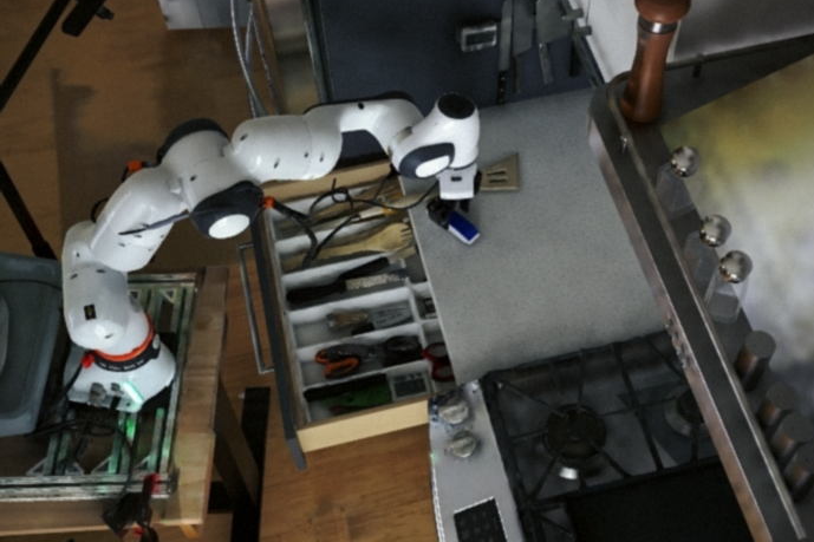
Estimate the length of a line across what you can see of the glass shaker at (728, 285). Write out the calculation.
Physical size: about 4.0 cm
Edge pixels: (711, 279), (746, 292)
Apparent size = sqrt((746 - 711)^2 + (292 - 279)^2) = 37 px
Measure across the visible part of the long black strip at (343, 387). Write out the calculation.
Physical size: about 17.2 cm
Edge pixels: (304, 396), (386, 378)
Apparent size = sqrt((386 - 304)^2 + (396 - 378)^2) = 84 px
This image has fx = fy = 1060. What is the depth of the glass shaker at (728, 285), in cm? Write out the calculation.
Depth = focal length * physical size / apparent size = 1060 * 4.0 / 37 = 114.6 cm
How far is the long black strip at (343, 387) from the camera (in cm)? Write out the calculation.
Depth = focal length * physical size / apparent size = 1060 * 17.2 / 84 = 217.0 cm
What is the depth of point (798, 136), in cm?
116.3
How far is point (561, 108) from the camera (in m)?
2.44
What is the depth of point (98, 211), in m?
3.41
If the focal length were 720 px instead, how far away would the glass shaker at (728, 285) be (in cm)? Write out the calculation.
Depth = focal length * physical size / apparent size = 720 * 4.0 / 37 = 77.8 cm
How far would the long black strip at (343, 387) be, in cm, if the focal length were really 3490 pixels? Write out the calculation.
Depth = focal length * physical size / apparent size = 3490 * 17.2 / 84 = 714.6 cm
